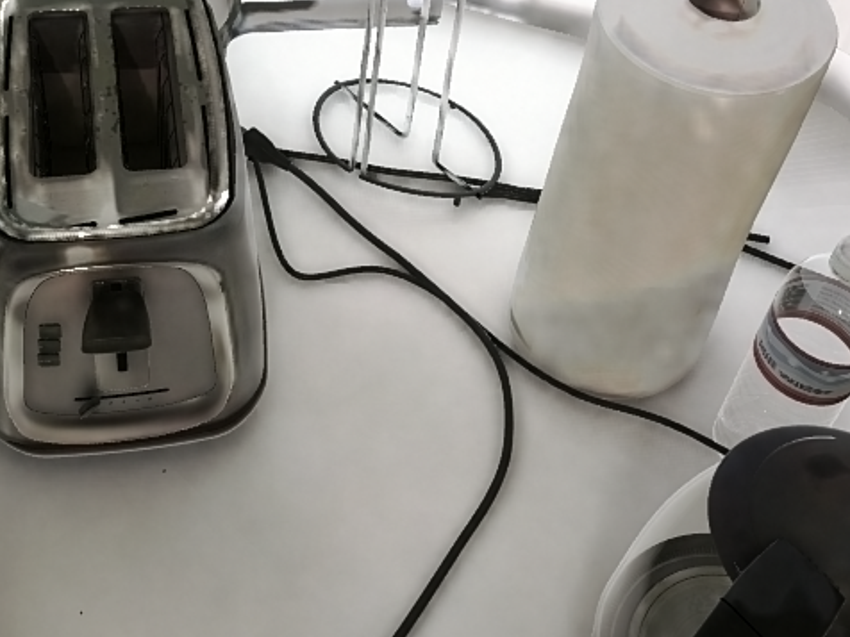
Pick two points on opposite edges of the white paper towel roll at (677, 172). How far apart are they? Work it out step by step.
Real span ~ 12.2 cm
Endpoints: (562, 122), (760, 209)
Apparent span = sqrt((760 - 562)**2 + (209 - 122)**2) = 216 px
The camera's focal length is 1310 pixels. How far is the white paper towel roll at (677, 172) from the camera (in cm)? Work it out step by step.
Distance from the camera = focal length * real span / apparent span = 1310 * 12.2 / 216 = 74.0 cm
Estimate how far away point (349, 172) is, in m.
0.96
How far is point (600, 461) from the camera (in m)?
0.83
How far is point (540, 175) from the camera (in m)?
0.99
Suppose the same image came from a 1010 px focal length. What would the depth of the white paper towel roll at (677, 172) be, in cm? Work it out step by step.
Distance from the camera = focal length * real span / apparent span = 1010 * 12.2 / 216 = 57.0 cm
